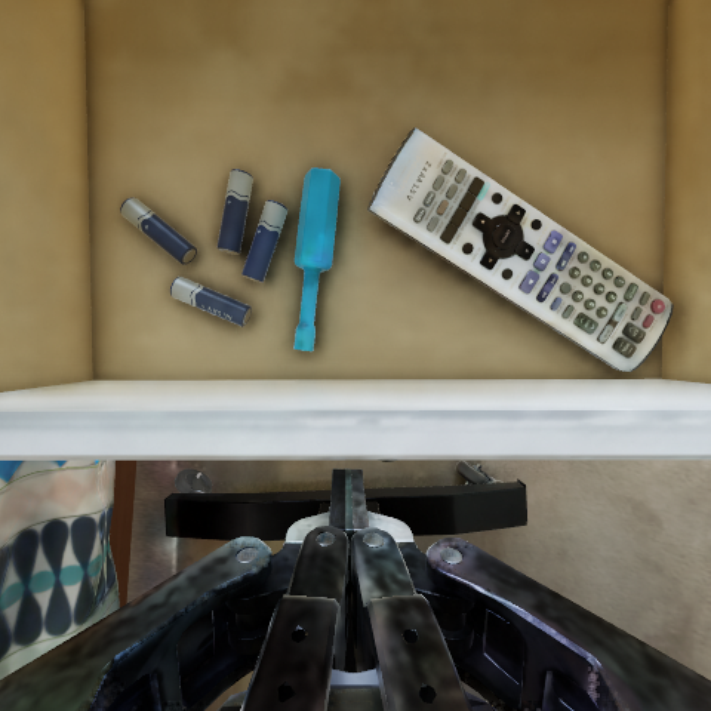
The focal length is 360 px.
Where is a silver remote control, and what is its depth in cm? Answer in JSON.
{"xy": [448, 205], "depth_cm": 20.0}
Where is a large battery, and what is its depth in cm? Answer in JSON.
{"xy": [259, 261], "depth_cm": 22.0}
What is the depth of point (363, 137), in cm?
23.0
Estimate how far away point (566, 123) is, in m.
0.229
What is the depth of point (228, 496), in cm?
64.2
